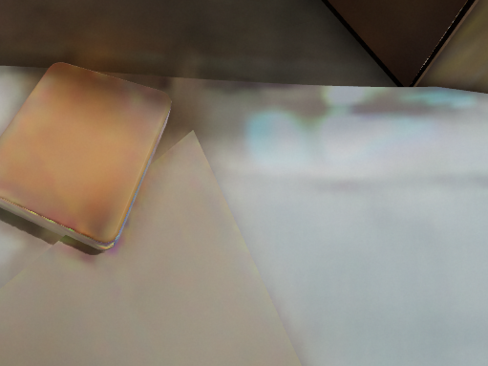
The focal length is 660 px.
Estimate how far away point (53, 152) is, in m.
0.138
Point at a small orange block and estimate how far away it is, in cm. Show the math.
Location: (65, 164)
Endpoints: (39, 225), (101, 73)
Size in the image = sqrt((101 - 39)**2 + (225 - 73)**2) = 164 px
Physical size ~ 3.5 cm
Depth = focal length * physical size / size in the image = 660 * 3.5 / 164 = 14.1 cm
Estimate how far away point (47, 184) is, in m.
0.135
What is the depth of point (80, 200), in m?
0.135
